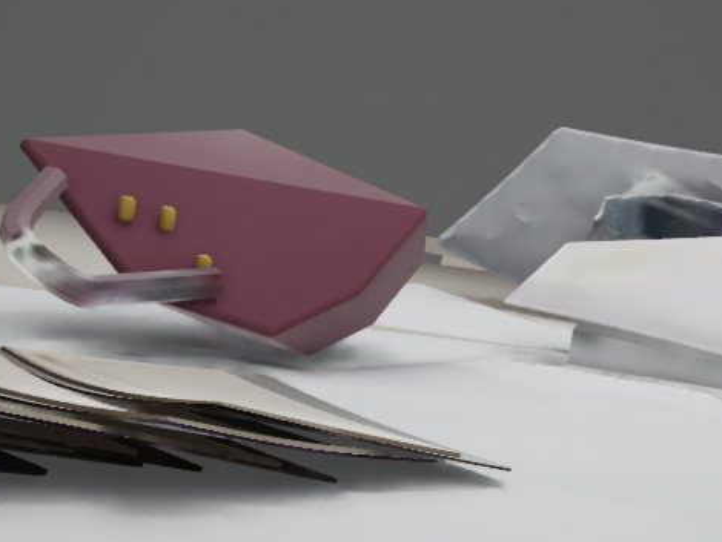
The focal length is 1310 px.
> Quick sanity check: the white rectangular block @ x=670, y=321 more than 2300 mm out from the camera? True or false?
False
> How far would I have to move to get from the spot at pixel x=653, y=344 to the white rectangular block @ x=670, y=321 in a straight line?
The estimated distance from the white rectangular block @ x=670, y=321 to the spot at pixel x=653, y=344 is 26 mm.
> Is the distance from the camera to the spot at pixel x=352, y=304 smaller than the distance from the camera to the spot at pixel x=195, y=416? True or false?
False
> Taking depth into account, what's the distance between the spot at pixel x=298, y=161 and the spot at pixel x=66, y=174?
From the spot at pixel x=298, y=161 to the spot at pixel x=66, y=174 it is 185 mm.
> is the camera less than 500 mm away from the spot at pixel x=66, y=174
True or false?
False
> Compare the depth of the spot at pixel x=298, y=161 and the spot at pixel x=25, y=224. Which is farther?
Between the spot at pixel x=298, y=161 and the spot at pixel x=25, y=224, the more distant from the lens is the spot at pixel x=298, y=161.
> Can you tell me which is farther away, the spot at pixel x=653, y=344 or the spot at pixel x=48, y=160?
Looking at the spot at pixel x=653, y=344 and the spot at pixel x=48, y=160, the one further back is the spot at pixel x=653, y=344.
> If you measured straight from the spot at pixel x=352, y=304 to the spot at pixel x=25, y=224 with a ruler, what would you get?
Between the spot at pixel x=352, y=304 and the spot at pixel x=25, y=224, the distance is 217 mm.
